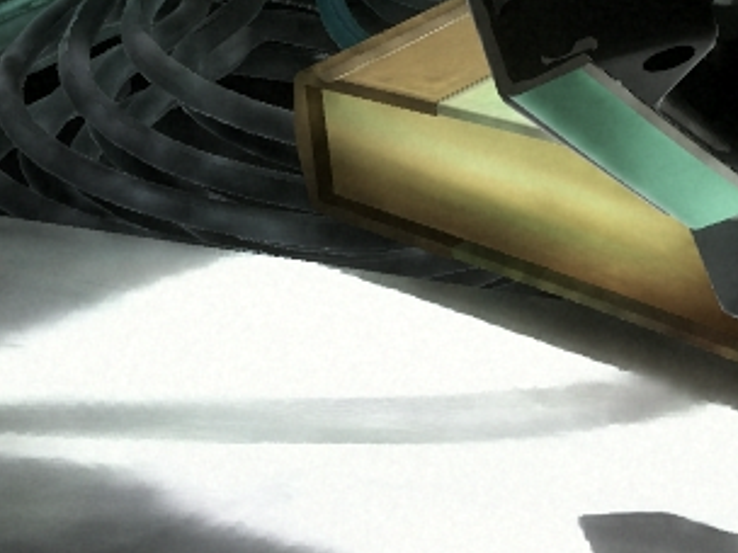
The surface at (581,469) is at a depth of 0.639 m.
From the viewpoint of this photo, the surface at (409,432) is 0.650 m away.
The surface at (433,292) is at a depth of 0.727 m.
The estimated distance from the surface at (144,435) to the surface at (110,231) is 0.146 m.
